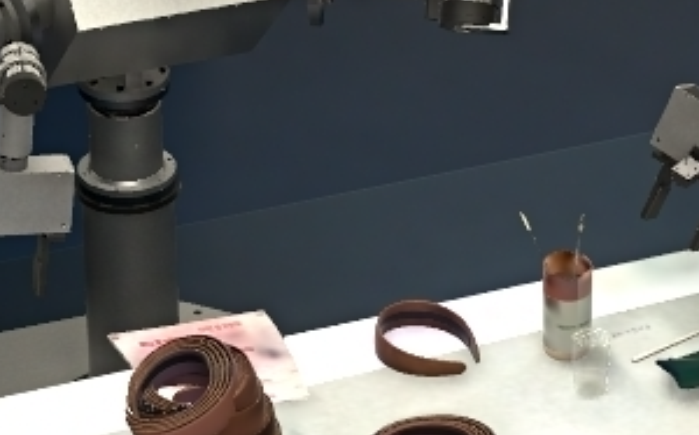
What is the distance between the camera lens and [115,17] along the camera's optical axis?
4603 mm

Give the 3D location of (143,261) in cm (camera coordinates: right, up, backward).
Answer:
(-28.4, -6.1, -506.5)

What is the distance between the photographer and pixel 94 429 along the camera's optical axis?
4.470 m

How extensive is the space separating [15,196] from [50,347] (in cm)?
109.4

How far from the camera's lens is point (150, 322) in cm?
511.8

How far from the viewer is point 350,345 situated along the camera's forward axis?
4631 millimetres

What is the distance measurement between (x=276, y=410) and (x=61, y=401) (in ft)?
0.868

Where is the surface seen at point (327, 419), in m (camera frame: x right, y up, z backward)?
(-0.027, -0.248, -4.484)

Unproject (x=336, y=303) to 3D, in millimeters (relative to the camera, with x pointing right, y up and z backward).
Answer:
(-21, -144, -6121)

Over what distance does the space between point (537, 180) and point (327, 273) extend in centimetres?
48.4

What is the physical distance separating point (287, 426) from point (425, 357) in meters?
0.232

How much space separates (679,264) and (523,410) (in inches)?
16.17

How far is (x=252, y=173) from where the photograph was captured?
21.323 feet

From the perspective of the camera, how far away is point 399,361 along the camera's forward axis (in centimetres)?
456.4

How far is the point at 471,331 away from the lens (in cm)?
460.3

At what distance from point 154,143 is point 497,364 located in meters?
0.676

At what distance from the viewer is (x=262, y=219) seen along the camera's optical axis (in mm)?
6359

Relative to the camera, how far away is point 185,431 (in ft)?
13.889
